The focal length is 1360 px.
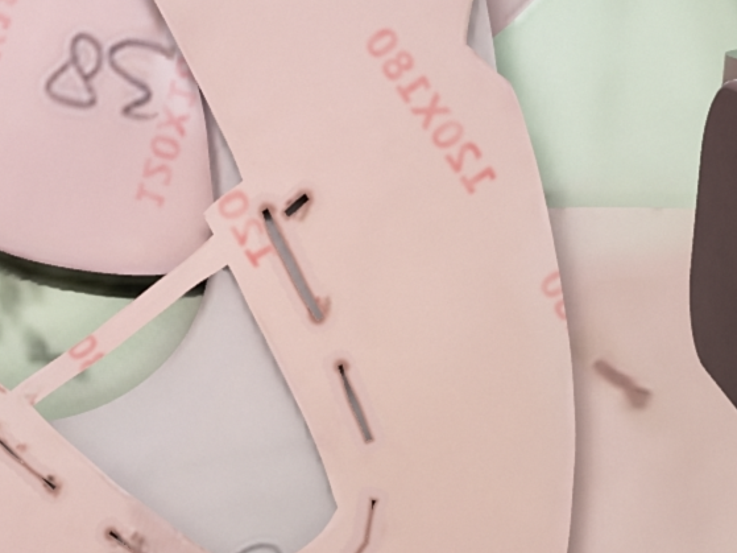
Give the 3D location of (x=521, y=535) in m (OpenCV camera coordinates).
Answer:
(0.028, 0.048, 0.256)

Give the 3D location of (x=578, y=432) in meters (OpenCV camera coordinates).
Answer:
(0.039, 0.029, 0.259)

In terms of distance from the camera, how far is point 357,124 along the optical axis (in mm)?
242

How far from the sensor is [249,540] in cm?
25.9

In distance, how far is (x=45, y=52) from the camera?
24.4 centimetres

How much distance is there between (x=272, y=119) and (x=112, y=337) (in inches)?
1.98

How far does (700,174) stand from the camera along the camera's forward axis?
14.6 cm

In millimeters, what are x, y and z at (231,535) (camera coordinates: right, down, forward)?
(-26, 49, 259)

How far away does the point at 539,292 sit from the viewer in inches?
9.74

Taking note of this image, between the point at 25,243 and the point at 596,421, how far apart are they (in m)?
0.112

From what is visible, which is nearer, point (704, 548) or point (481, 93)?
point (481, 93)

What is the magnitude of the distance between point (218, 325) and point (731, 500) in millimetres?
101

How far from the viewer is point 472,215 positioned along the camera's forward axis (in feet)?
0.804

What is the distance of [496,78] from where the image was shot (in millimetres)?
241

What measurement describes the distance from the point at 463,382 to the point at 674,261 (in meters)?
0.044

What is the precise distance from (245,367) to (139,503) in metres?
0.033

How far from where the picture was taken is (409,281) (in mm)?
247

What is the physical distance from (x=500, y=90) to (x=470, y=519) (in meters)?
0.079

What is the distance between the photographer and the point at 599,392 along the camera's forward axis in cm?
25.7
